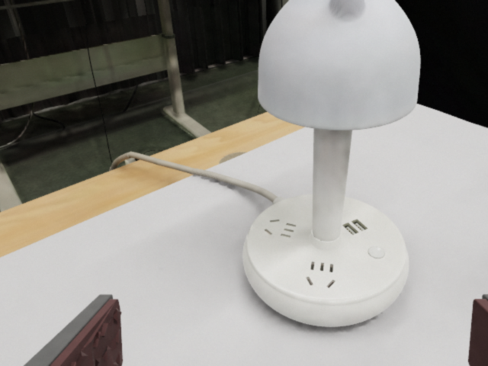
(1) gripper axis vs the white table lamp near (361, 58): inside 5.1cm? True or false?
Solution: false
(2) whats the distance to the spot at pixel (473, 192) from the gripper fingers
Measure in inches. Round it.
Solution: It's 13in.
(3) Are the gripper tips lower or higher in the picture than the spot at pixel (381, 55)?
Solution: The gripper tips are lower in the picture.
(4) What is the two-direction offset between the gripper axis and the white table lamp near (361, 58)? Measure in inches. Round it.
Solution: It's 1in right and 3in up.
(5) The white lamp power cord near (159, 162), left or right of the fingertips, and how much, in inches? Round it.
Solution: Estimate: 5in left.
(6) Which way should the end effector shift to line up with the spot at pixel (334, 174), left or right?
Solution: Going by the photo, right.
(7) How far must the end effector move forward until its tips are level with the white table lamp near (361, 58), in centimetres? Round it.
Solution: 9cm along the approach axis.
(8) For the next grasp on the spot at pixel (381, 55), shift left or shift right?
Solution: It's right for the spot at pixel (381, 55).
